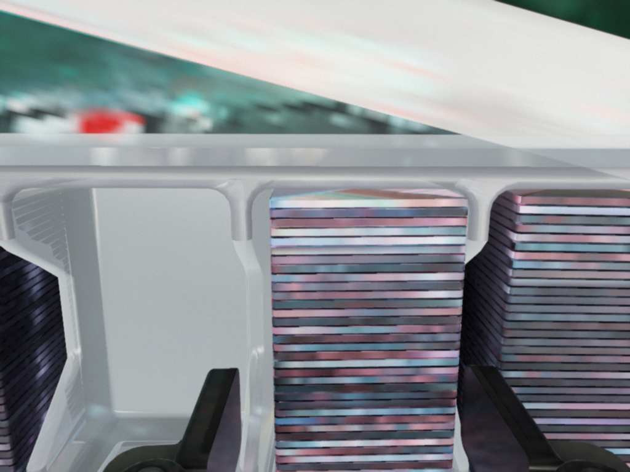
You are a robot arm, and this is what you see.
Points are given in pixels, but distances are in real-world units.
**Question:** How far is pixel column 300, row 308 from pixel column 285, row 231?
**Answer:** Approx. 0.021 m

**Question:** How far does pixel column 88, row 89 lie from the point of view of this shot?
**Answer:** Approx. 0.162 m

**Question:** distance from camera to pixel column 461, row 263?
**Answer:** Approx. 0.127 m

**Question:** Which one is closer up, pixel column 300, row 308 or pixel column 96, row 127?
**Answer:** Pixel column 300, row 308

**Question:** Tell me the distance from the viewpoint to pixel column 349, row 302.
**Answer:** Approx. 0.128 m

**Question:** For this image, determine the depth of pixel column 541, row 244.
**Answer:** Approx. 0.126 m

**Question:** Estimate the camera's range to pixel column 285, row 231.
**Answer:** Approx. 0.124 m

